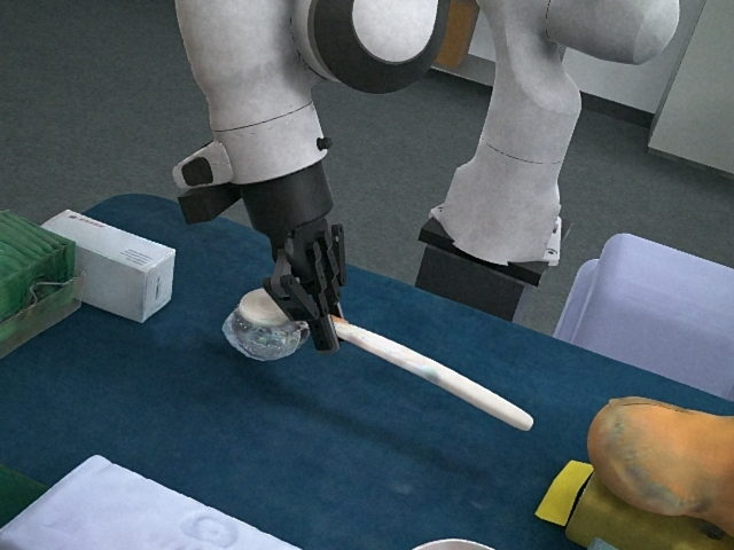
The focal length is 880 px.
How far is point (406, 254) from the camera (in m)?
2.775
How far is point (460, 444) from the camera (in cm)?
83.0
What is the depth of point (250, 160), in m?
0.709
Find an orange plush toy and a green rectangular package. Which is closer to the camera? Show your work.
Orange plush toy: pixel (668, 458), depth ≈ 68.5 cm
Green rectangular package: pixel (55, 303), depth ≈ 83.7 cm
Comparison: 68.5 < 83.7
Answer: orange plush toy
